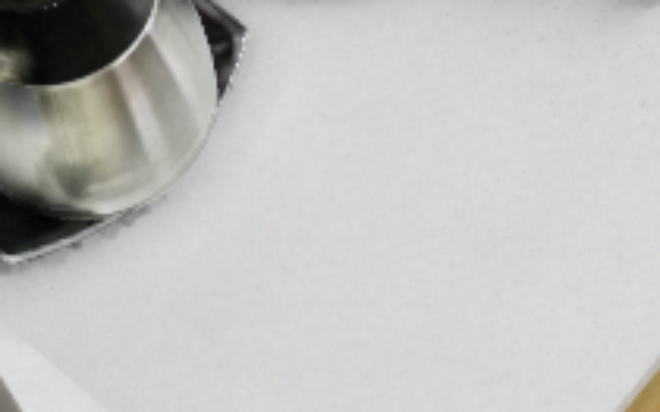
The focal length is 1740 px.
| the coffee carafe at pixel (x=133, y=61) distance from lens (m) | 0.903 |
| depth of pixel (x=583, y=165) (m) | 1.015 |
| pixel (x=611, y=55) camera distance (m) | 1.044 |
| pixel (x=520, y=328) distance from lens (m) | 0.976 |
